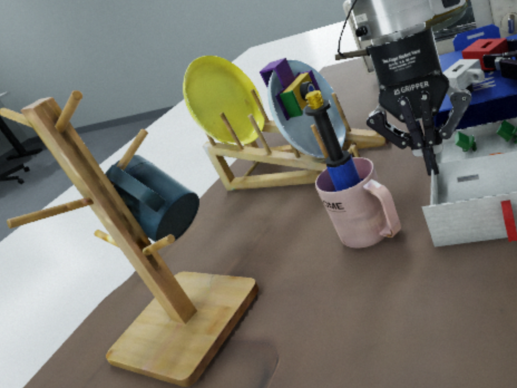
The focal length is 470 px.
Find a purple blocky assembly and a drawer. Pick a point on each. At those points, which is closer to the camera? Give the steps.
Purple blocky assembly: pixel (290, 105), depth ≈ 77.2 cm
Drawer: pixel (484, 222), depth ≈ 54.5 cm
Compare the depths: 54.5 < 77.2
Answer: drawer
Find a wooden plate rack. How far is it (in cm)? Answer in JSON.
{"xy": [280, 154], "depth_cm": 83.4}
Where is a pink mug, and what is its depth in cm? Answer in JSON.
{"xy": [369, 213], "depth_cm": 60.6}
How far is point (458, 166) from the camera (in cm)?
61.7
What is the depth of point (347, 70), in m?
1.30
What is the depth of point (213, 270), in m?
0.72
